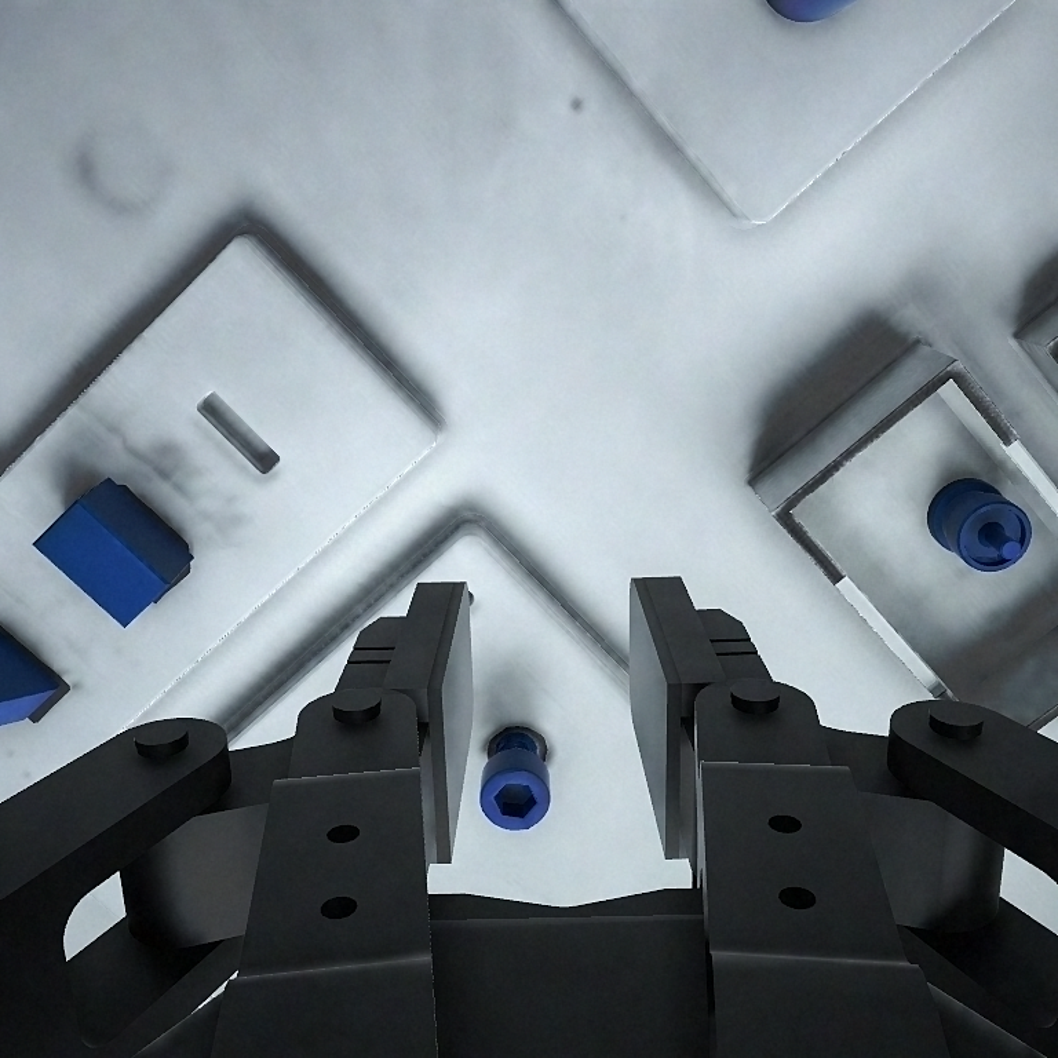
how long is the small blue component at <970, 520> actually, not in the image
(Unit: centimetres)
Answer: 1.9 cm.
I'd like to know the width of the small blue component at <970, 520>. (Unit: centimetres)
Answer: 1.3 cm.
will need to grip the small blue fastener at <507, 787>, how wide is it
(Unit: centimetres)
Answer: 1.2 cm.
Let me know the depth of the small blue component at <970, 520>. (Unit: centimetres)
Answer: 19.8 cm.
